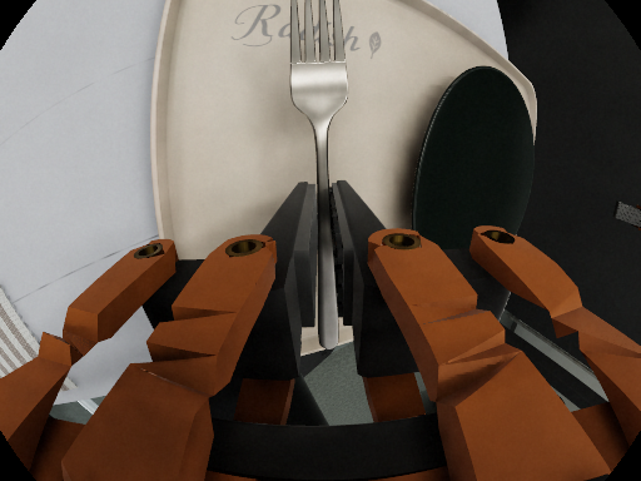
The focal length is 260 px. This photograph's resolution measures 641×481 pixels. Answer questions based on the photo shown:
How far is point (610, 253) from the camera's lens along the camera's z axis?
0.50m

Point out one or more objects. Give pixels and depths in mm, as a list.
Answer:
- silver metal fork (317, 92): 93 mm

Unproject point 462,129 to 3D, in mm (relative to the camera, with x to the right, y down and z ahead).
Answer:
(108, -84, 162)

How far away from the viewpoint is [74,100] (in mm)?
73

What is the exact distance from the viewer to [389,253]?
1.35 inches

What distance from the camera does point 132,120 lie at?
9.4cm

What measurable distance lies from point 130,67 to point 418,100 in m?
0.18

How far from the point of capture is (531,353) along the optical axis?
78.0 cm

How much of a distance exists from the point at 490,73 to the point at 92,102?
0.26 m

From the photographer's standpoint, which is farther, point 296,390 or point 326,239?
point 296,390

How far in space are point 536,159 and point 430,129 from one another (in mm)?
1044

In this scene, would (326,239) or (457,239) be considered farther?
(457,239)

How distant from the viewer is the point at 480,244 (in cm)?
3.7

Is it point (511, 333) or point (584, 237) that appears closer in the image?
point (584, 237)

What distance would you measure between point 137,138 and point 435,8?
8.20 inches

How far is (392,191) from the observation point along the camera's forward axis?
0.17m

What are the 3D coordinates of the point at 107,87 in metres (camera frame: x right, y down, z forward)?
(-0.107, -0.077, 0.080)

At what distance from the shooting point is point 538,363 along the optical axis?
724 mm
